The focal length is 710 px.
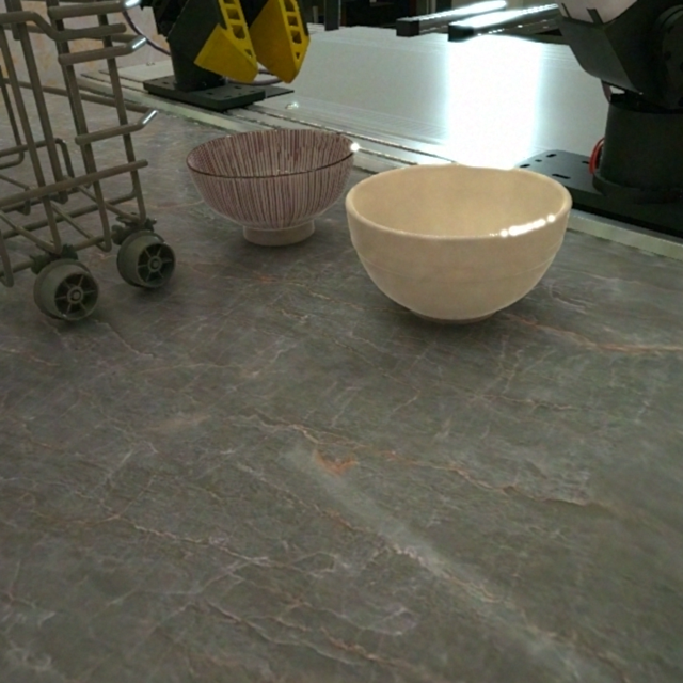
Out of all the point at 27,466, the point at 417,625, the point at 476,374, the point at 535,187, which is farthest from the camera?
the point at 535,187

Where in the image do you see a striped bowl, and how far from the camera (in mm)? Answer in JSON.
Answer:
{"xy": [290, 190], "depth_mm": 431}

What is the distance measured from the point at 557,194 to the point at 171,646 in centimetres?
28.0

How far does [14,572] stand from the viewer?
9.70 inches

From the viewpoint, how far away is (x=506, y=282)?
0.335m

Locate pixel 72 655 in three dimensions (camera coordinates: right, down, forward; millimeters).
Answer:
(-83, 96, 217)

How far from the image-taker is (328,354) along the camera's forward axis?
358mm

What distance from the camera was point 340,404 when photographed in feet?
1.053

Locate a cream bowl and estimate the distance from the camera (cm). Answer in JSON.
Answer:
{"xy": [401, 233], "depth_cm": 32.5}

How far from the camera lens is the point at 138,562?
247mm

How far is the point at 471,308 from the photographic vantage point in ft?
1.142

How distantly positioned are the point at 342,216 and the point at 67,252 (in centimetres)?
20.4

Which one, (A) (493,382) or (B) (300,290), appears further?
(B) (300,290)

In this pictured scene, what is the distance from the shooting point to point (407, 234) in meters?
0.324

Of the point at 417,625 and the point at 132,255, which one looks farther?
the point at 132,255

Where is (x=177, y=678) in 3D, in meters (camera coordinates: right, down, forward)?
(-0.048, 0.099, 0.209)

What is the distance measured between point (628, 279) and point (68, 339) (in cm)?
31.9

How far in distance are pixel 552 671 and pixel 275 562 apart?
94 mm

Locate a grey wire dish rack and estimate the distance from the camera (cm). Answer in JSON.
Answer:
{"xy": [64, 299], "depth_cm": 39.2}

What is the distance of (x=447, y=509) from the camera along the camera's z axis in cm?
26.1
